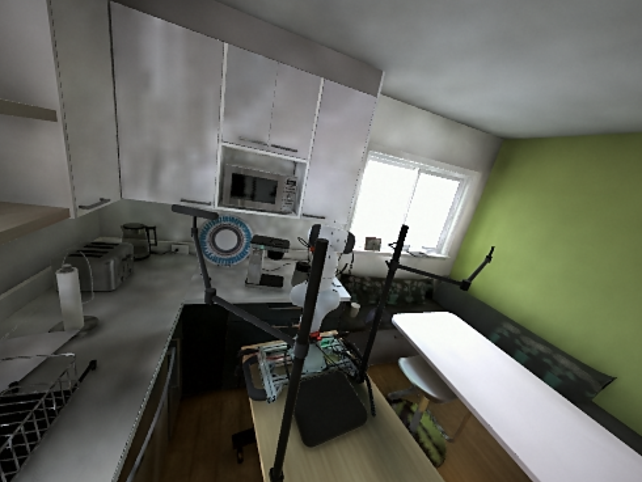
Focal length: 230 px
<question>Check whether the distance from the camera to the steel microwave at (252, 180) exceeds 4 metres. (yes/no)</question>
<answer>no</answer>
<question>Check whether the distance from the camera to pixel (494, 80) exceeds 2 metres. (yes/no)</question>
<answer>no</answer>
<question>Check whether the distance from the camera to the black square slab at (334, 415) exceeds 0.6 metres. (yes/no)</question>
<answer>yes</answer>
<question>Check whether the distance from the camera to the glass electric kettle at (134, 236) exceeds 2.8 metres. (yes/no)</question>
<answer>no</answer>
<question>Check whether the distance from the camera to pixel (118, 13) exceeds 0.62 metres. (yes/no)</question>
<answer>yes</answer>
